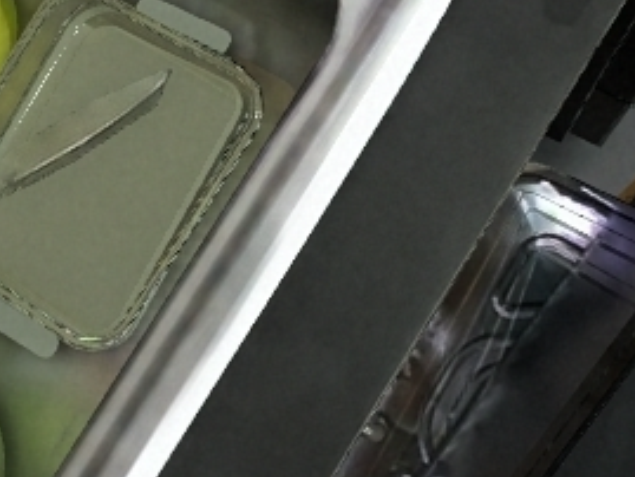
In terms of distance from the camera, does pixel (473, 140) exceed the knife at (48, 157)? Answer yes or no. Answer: No
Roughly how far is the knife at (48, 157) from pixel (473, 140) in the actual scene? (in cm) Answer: Best guess: 25.3 cm.
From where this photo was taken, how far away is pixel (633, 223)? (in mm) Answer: That's 568 mm.
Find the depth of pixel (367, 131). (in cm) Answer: Maybe 33.2 cm.
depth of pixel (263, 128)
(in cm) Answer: About 47.5 cm.
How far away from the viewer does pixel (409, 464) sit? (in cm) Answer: Close to 55.7 cm.
